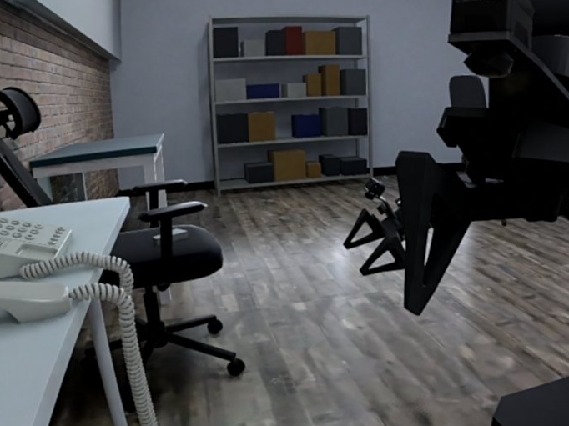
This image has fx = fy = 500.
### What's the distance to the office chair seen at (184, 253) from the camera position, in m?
1.53 metres

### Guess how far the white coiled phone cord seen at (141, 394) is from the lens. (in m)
0.52 metres

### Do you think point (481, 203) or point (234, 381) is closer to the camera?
point (481, 203)

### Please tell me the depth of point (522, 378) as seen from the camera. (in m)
1.50 metres

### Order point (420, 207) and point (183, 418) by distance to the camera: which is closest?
point (420, 207)

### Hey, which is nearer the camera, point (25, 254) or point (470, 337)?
point (25, 254)

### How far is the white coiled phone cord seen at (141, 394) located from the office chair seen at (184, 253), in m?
1.03 metres

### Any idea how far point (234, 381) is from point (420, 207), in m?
1.56 metres

